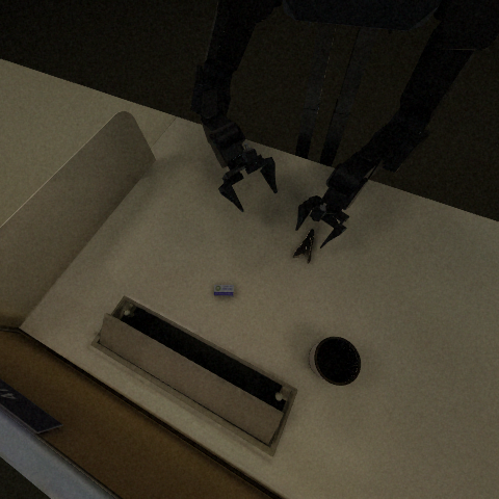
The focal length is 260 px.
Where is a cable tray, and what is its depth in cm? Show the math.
Position in the image: (211, 396)
Endpoints: (101, 329), (276, 428)
Size in pixels = √((276 - 101)² + (428 - 329)²) = 201 px
Actual size ≈ 45.9 cm
Depth = focal length · actual size / size in pixels = 260 · 45.9 / 201 = 59.4 cm
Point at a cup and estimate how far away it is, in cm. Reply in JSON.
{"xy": [325, 362], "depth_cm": 59.4}
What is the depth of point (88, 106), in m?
1.007
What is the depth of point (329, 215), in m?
0.615
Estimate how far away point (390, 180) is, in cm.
170.2
